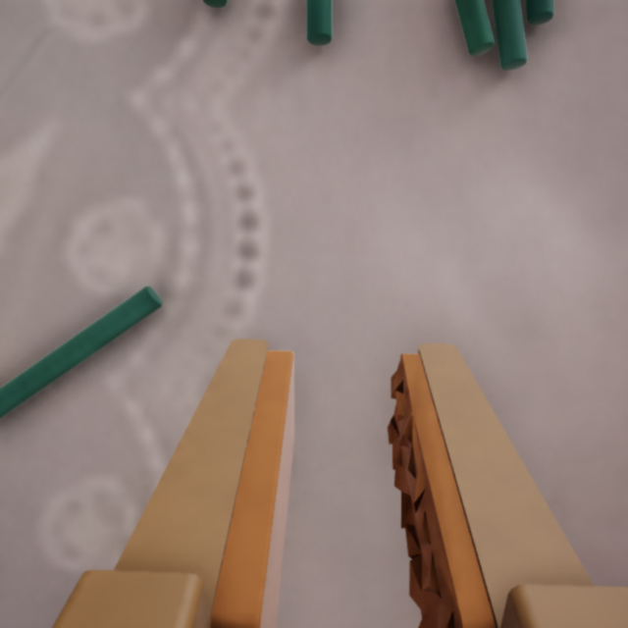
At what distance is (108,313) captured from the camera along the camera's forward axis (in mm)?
110

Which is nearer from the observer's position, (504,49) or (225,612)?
(225,612)

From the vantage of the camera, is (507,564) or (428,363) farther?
(428,363)

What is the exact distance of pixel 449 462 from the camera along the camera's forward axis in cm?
4.8

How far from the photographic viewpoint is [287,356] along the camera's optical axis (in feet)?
0.208

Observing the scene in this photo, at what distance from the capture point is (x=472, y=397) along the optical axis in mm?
56

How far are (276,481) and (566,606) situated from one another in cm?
2.3

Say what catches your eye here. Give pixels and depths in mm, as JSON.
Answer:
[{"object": "green stick", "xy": [324, 9], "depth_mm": 107}]

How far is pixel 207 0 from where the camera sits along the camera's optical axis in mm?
109

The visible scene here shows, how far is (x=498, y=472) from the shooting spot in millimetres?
46

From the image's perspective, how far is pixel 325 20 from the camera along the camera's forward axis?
0.351 feet

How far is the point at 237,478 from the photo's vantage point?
45mm

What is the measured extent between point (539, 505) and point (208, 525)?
24mm

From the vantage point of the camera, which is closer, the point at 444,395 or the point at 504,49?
the point at 444,395

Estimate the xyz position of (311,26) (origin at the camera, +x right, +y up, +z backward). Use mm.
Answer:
(0, 54, -107)

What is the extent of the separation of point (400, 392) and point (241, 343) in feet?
0.062

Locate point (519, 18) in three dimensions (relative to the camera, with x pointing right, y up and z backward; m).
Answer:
(0.038, 0.055, -0.106)
